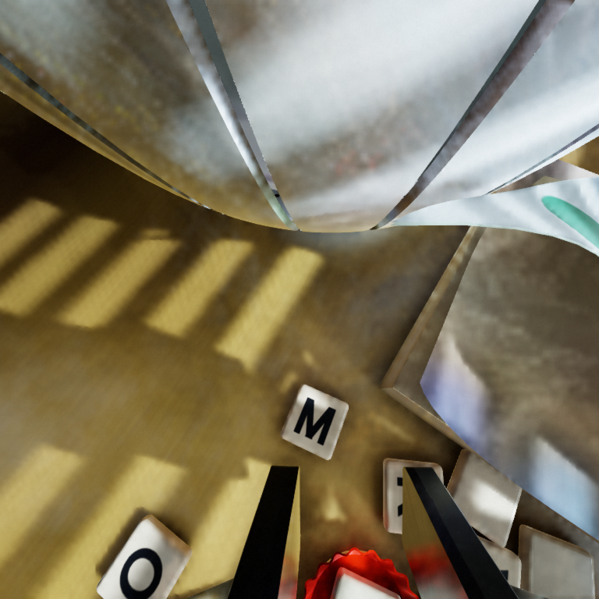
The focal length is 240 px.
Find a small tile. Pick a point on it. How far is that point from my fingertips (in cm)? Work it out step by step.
Where the fingertips would meet: at (350, 499), depth ≈ 6.3 cm
Small tile: at (321, 420), depth ≈ 8.2 cm
Forward = object depth - fingertip depth = 8.2 - 6.3 = 1.9 cm
Right of the fingertips ≈ -0.8 cm
Down from the fingertips ≈ -1.2 cm
Total distance = √(forward² + right² + down²) = √(1.9² + (-0.8)² + (-1.2)²) = 2.4 cm
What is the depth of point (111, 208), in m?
0.120
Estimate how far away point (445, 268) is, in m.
0.108
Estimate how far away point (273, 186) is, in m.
0.071
